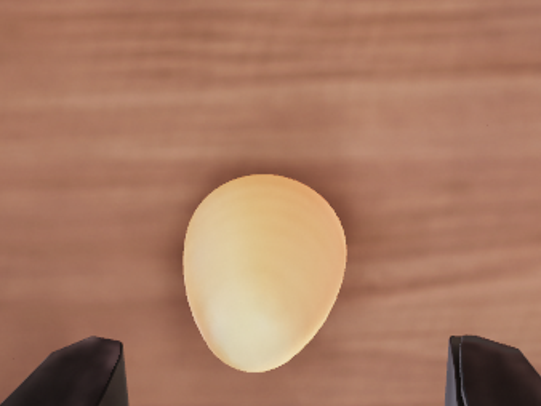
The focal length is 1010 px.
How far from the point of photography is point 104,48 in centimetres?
20.6

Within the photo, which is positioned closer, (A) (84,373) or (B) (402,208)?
(A) (84,373)

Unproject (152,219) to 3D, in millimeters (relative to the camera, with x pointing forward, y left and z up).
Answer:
(218, 25, -4)

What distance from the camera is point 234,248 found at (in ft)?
0.618

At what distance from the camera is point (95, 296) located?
0.740ft

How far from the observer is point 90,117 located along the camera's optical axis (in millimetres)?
212

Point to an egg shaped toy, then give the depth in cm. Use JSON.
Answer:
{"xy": [268, 230], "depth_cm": 19.1}

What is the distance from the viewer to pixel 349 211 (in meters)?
0.215

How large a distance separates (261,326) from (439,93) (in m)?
0.064

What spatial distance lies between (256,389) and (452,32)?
92 millimetres

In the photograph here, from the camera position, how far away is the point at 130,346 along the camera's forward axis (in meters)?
0.229

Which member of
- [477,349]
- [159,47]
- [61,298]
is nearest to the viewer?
[477,349]

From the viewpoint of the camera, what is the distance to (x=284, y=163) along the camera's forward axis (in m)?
0.212

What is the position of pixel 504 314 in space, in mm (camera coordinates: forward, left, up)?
(221, -52, -25)

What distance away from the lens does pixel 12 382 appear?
23.4 centimetres

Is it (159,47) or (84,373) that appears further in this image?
(159,47)

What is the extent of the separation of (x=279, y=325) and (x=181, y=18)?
0.217 ft

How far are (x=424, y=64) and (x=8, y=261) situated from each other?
9.9 cm
